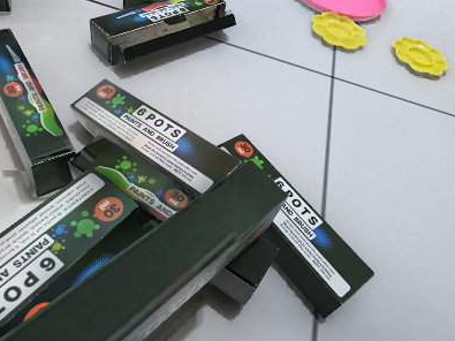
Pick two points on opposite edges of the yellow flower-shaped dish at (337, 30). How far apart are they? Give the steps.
Physical size ≈ 7.9 cm
Opposite edges: (313, 24), (366, 38)
Size in pixels = √((366 - 313)² + (38 - 24)²) = 55 px
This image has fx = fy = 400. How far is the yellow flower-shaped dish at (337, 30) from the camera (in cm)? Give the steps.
Depth = focal length × physical size / size in pixels = 400 × 7.9 / 55 = 57.5 cm
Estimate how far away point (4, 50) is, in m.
0.352
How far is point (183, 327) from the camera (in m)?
0.283
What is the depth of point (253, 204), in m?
0.231
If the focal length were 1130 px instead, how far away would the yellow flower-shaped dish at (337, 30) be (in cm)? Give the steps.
Depth = focal length × physical size / size in pixels = 1130 × 7.9 / 55 = 162.3 cm
